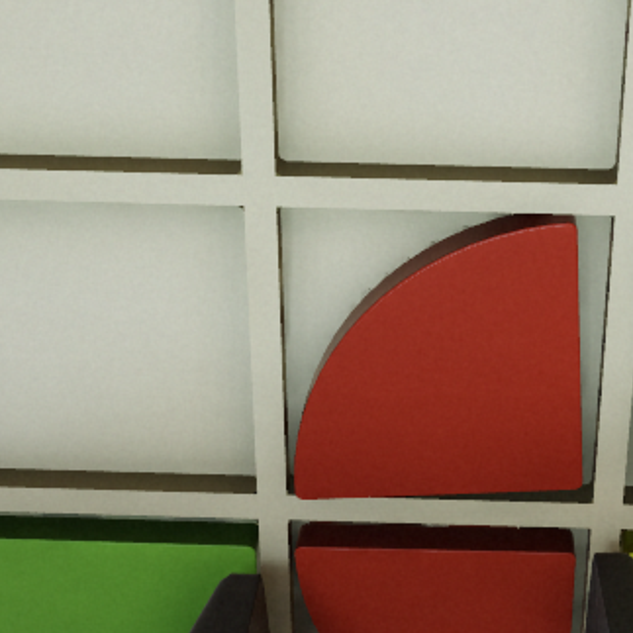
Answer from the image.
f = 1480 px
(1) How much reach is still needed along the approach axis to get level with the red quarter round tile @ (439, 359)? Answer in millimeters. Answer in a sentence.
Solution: The along-axis distance from the fingertips to the red quarter round tile @ (439, 359) works out to 9 millimeters.
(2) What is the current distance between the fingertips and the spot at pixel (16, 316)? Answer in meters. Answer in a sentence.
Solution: The distance from the fingertips to the spot at pixel (16, 316) is 0.043 meters.
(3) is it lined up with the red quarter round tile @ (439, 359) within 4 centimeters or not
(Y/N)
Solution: Y
